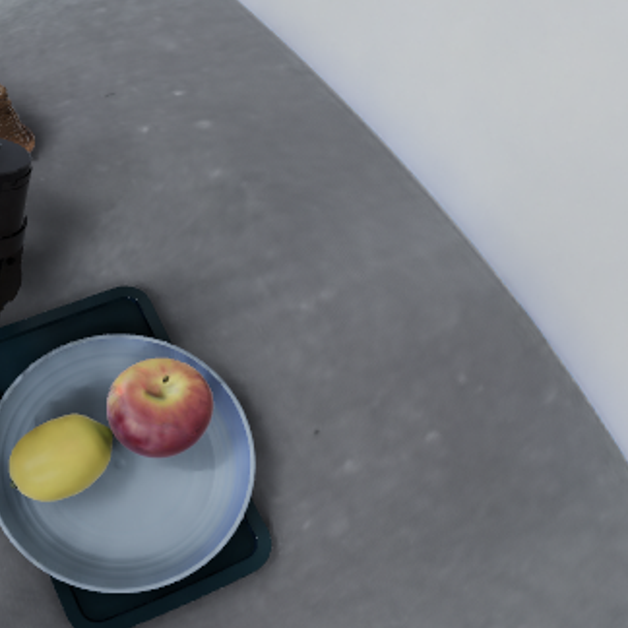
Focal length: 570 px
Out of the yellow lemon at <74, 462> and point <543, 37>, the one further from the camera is point <543, 37>.
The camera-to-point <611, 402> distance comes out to 55.0 centimetres.
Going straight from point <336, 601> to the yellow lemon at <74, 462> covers 22.5 centimetres.
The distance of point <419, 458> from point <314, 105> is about 45.1 centimetres.
